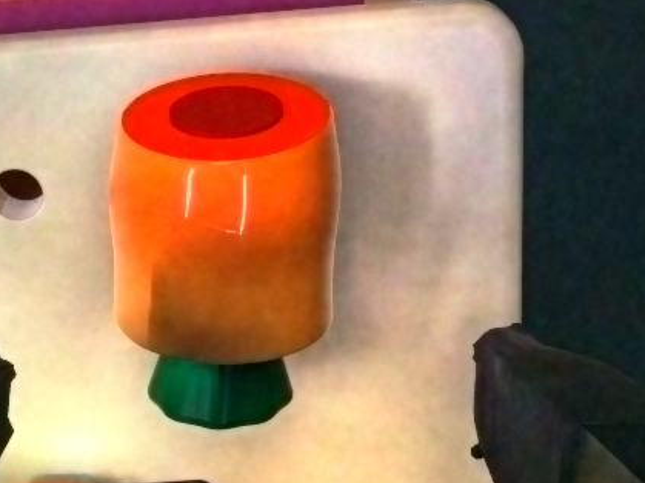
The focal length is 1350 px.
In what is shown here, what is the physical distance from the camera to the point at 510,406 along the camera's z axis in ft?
0.453

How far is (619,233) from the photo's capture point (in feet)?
1.066

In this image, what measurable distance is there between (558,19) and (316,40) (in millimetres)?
128

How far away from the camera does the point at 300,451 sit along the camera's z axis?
21.4 cm

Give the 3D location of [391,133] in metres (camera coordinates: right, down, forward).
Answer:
(0.010, -0.016, 0.196)

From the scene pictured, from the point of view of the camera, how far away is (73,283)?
0.658 feet

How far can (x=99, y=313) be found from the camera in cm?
20.3

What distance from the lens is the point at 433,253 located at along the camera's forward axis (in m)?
0.203

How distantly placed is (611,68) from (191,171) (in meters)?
0.168

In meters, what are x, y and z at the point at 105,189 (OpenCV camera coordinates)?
(-0.032, -0.008, 0.196)

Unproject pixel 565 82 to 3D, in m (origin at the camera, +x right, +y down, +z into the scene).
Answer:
(0.055, -0.036, 0.310)

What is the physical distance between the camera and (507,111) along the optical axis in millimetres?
196

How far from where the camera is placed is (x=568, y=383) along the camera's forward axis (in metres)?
0.132

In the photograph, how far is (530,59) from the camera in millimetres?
308
